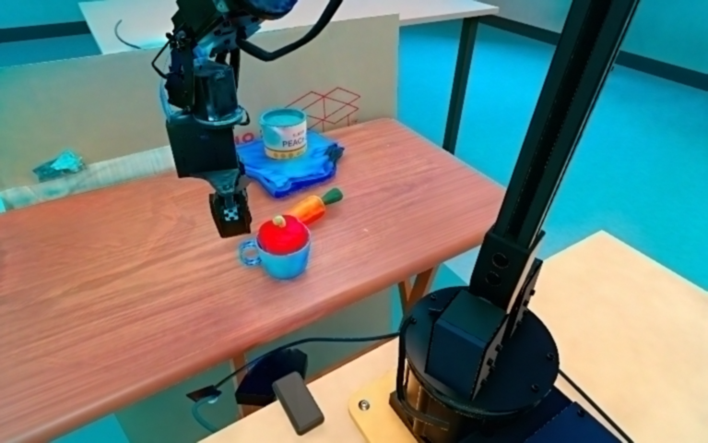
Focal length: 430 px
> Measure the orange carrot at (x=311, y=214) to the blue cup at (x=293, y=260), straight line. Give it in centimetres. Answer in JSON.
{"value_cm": 9.7}
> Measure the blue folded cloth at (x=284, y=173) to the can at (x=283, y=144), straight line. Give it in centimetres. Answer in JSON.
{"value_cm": 5.0}
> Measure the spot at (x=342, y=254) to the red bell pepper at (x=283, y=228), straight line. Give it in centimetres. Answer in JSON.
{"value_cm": 8.6}
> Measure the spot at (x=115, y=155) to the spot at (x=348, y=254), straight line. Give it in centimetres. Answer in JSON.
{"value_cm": 34.6}
